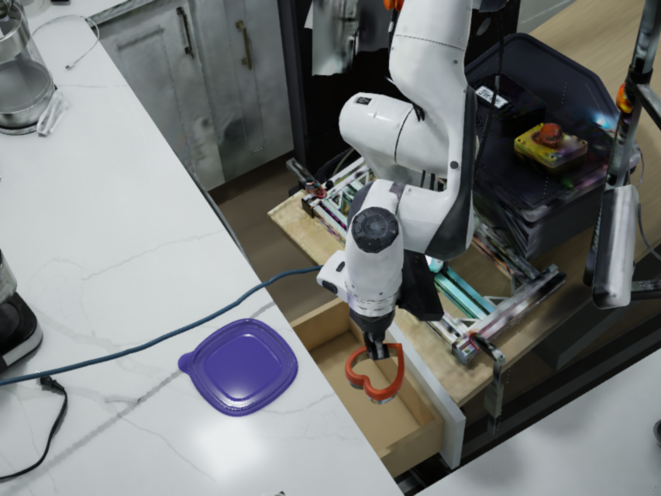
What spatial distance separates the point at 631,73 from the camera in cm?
157.3

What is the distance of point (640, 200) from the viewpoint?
7.164 ft

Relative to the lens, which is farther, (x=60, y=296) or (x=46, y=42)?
(x=46, y=42)

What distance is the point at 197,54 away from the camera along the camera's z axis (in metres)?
2.645

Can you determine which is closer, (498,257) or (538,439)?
(538,439)

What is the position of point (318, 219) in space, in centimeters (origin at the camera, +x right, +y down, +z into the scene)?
(-2.5, -6.0, 220.4)

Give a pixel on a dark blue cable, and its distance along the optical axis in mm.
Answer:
[70,367], 1652 mm

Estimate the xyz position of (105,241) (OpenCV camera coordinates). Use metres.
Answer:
(-0.431, -0.013, 1.975)

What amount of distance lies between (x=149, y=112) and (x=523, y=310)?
119.4 centimetres

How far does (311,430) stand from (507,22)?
1.822 meters

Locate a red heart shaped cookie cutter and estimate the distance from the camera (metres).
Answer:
[387,394], 1.696 metres

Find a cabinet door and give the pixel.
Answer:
(240, 119)

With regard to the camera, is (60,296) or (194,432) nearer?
(194,432)

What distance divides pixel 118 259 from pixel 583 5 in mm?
1323

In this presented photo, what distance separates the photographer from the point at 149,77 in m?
2.614

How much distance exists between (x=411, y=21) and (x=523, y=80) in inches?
27.25

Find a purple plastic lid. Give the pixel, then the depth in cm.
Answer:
[253,355], 181.1 cm

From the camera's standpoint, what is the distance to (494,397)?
6.678 feet

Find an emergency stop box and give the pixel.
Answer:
[576,148]

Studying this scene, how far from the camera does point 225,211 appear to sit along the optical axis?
316.4 cm

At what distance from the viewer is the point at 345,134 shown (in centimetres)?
183.4

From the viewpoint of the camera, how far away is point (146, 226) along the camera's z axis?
1991 millimetres
